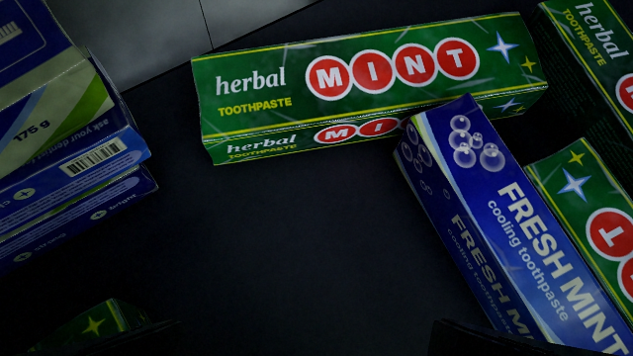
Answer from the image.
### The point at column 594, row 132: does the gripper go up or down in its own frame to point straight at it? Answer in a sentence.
To aim directly at the point at column 594, row 132, the end effector must shift, in its own frame, down.

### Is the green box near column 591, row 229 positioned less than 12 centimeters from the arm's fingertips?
Nope

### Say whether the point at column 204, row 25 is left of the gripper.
Yep

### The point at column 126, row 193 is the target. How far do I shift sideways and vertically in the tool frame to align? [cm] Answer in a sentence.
The sideways and vertical offset from the gripper's axis to the point at column 126, row 193 is 9.5 centimeters left and 6.0 centimeters down.

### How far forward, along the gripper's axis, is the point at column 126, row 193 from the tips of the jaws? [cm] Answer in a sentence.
The forward offset of the point at column 126, row 193 from the gripper's fingertips along the gripper's pointing direction is 13.9 centimeters.

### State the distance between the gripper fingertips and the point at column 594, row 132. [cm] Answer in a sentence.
The distance from the fingertips to the point at column 594, row 132 is 22.6 centimeters.

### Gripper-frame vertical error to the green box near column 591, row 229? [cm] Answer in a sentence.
The up/down move of the end effector in its own frame that lines it up with the green box near column 591, row 229 is 5.9 centimeters down.

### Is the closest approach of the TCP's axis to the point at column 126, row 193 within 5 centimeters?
Nope

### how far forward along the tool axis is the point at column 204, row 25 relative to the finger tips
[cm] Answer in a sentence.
Looking down the gripper's axis, the fingertips are behind the point at column 204, row 25 by 23.8 centimeters.

